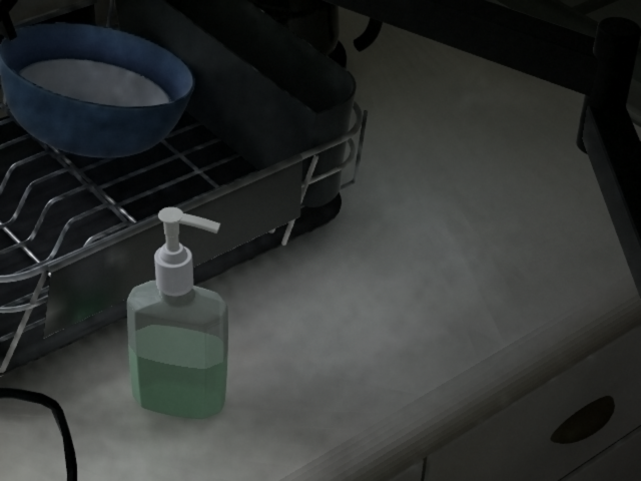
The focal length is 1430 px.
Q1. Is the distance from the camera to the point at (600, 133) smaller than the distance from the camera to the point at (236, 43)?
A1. yes

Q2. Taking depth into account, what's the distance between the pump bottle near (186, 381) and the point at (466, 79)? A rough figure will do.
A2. approx. 2 ft

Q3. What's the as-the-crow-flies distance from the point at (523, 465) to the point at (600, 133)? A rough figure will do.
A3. approx. 2 ft

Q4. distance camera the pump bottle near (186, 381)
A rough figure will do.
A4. approx. 3 ft

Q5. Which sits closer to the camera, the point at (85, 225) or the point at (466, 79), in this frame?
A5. the point at (85, 225)

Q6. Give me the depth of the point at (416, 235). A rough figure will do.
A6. approx. 4 ft

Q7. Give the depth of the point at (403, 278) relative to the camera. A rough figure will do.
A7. approx. 4 ft

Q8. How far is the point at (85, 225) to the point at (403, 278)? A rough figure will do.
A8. approx. 1 ft

